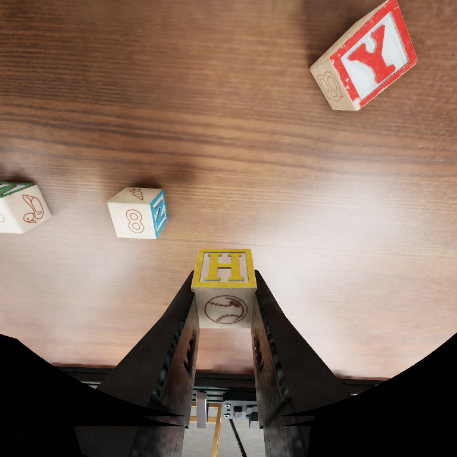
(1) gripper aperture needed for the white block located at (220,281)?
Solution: 29 millimetres
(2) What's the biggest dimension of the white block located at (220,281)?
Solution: 41 millimetres
